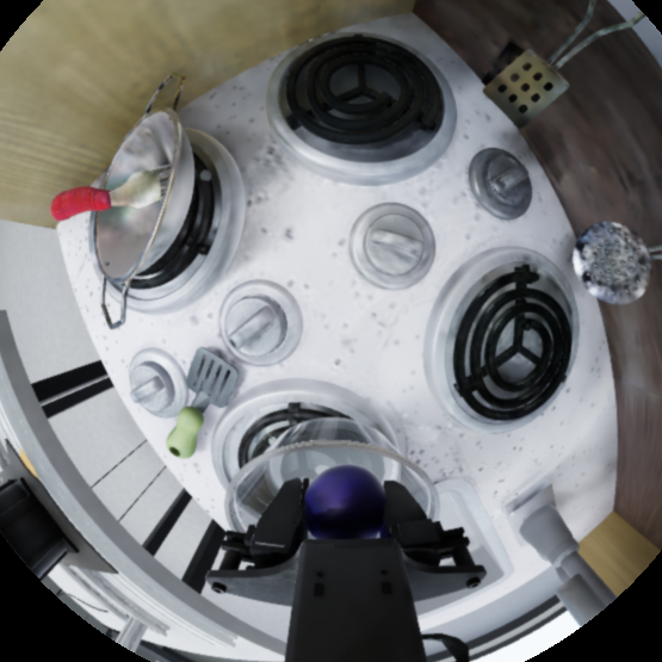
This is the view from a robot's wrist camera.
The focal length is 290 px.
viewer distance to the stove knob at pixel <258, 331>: 15.2 cm
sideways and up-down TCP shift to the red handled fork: 12.0 cm left and 16.0 cm up
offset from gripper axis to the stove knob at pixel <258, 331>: 4.7 cm left and 8.0 cm up
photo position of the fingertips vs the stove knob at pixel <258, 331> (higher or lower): lower
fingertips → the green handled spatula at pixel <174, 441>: 11.8 cm
